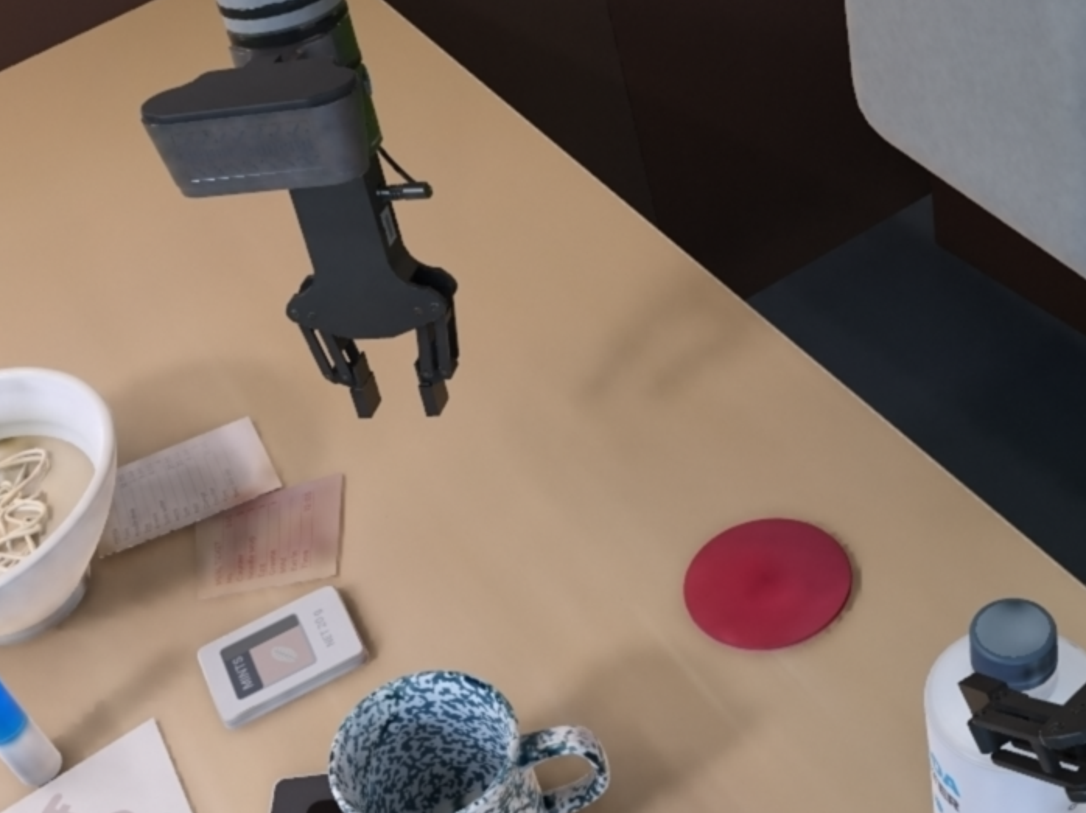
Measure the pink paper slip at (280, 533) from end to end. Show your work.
Actual size ≈ 9.4 cm
Opposite edges: (196, 548), (339, 524)
Size in the image = √((339 - 196)² + (548 - 524)²) = 145 px
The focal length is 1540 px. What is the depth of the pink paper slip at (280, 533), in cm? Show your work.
Distance = focal length × actual size / size in the image = 1540 × 9.4 / 145 = 99.8 cm
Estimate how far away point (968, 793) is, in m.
0.584
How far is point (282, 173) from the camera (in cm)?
66.0
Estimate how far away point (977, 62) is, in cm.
59.8
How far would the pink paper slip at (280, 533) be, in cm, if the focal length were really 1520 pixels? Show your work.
Distance = focal length × actual size / size in the image = 1520 × 9.4 / 145 = 98.5 cm
